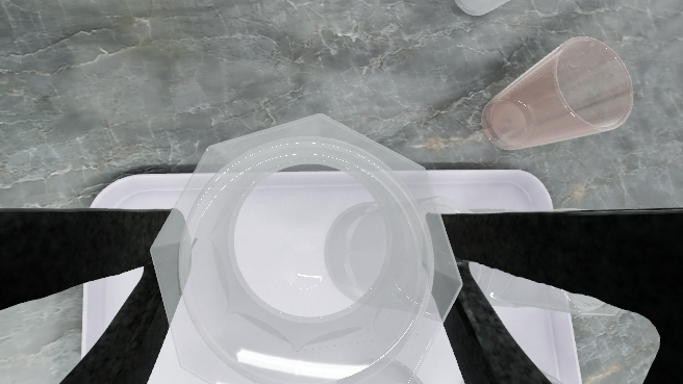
- I'd like to know the width of the red glass seen at (x=536, y=110). Use cm. Leave out the unit.
= 6.6
- Which would the camera see as farther away: the clear glass seen at (x=295, y=328) or the red glass seen at (x=536, y=110)?
= red glass
